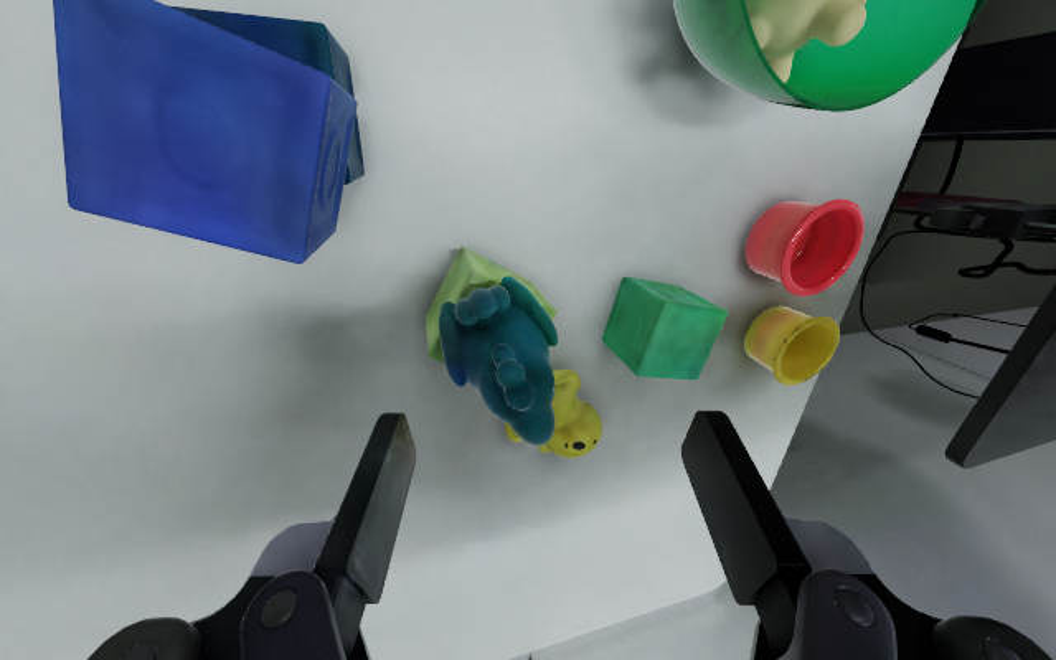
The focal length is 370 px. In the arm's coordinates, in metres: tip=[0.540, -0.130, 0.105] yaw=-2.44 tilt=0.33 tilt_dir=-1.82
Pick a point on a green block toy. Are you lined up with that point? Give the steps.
Green block toy: at (687, 330)
Where the gripper would land: (500, 312)
Error right in the image ≈ 0.127 m
Error up in the image ≈ -0.038 m
Image right, in the arm's axes = (cos(yaw), sin(yaw)) = (cos(-2.44), sin(-2.44)) = (-0.764, -0.645)
Image up, in the arm's axes = (-sin(yaw), cos(yaw)) = (0.645, -0.764)
Move = error right · image right + error up · image up = 0.127 · (-0.764, -0.645) + (-0.038) · (0.645, -0.764) = (-0.122, -0.053) m
Goal = tip + move = (0.540, -0.130) + (-0.122, -0.053) = (0.418, -0.183) m
Length of the move = √((-0.122)² + (-0.053)²) = 0.133 m
Lined up (within 0.02 m)? 0.133 ≥ 0.02, so no
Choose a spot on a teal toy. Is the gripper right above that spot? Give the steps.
Teal toy: at (518, 373)
Where the gripper would land: (500, 312)
Error right in the image ≈ -0.003 m
Error up in the image ≈ -0.007 m
Image right, in the arm's axes = (cos(yaw), sin(yaw)) = (cos(-2.44), sin(-2.44)) = (-0.764, -0.645)
Image up, in the arm's axes = (-sin(yaw), cos(yaw)) = (0.645, -0.764)
Move = error right · image right + error up · image up = -0.003 · (-0.764, -0.645) + (-0.007) · (0.645, -0.764) = (-0.002, 0.007) m
Goal = tip + move = (0.540, -0.130) + (-0.002, 0.007) = (0.538, -0.123) m
Length of the move = √((-0.002)² + 0.007²) = 0.007 m
Lined up (within 0.02 m)? 0.007 < 0.02, so yes
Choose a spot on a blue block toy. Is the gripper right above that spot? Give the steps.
Blue block toy: at (210, 152)
Where the gripper would land: (500, 312)
Error right in the image ≈ -0.082 m
Error up in the image ≈ 0.068 m
Image right, in the arm's axes = (cos(yaw), sin(yaw)) = (cos(-2.44), sin(-2.44)) = (-0.764, -0.645)
Image up, in the arm's axes = (-sin(yaw), cos(yaw)) = (0.645, -0.764)
Move = error right · image right + error up · image up = -0.082 · (-0.764, -0.645) + 0.068 · (0.645, -0.764) = (0.107, 0.001) m
Goal = tip + move = (0.540, -0.130) + (0.107, 0.001) = (0.647, -0.129) m
Length of the move = √(0.107² + 0.001²) = 0.107 m
Lined up (within 0.02 m)? 0.107 ≥ 0.02, so no
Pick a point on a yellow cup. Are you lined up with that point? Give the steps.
Yellow cup: at (804, 348)
Where the gripper would land: (500, 312)
Error right in the image ≈ 0.288 m
Error up in the image ≈ -0.093 m
Image right, in the arm's axes = (cos(yaw), sin(yaw)) = (cos(-2.44), sin(-2.44)) = (-0.764, -0.645)
Image up, in the arm's axes = (-sin(yaw), cos(yaw)) = (0.645, -0.764)
Move = error right · image right + error up · image up = 0.288 · (-0.764, -0.645) + (-0.093) · (0.645, -0.764) = (-0.280, -0.115) m
Goal = tip + move = (0.540, -0.130) + (-0.280, -0.115) = (0.260, -0.245) m
Length of the move = √((-0.280)² + (-0.115)²) = 0.303 m
Lined up (within 0.02 m)? 0.303 ≥ 0.02, so no
